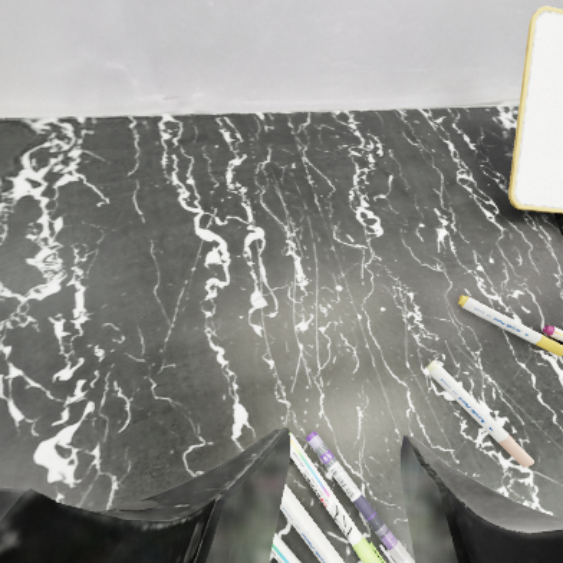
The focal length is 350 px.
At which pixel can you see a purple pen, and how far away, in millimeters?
[352, 489], 244 millimeters

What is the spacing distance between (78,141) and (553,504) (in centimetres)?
57.9

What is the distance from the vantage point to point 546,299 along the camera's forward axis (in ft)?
1.15

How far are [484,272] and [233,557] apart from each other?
0.39 m

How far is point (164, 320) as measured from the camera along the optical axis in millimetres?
329

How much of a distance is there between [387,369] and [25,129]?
17.17 inches

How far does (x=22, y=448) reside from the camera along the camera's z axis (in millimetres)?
274

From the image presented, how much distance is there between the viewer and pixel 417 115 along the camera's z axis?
503 millimetres

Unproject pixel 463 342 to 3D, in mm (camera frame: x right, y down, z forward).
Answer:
(190, 66, 321)

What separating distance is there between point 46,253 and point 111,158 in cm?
12.4

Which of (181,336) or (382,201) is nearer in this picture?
(181,336)

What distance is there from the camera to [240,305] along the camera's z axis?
1.112 feet

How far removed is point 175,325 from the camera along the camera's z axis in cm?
32.7

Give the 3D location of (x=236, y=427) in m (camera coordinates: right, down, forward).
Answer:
(-0.030, 0.123, 0.280)

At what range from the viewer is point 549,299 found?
0.35m

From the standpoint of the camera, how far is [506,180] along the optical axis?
44.8cm
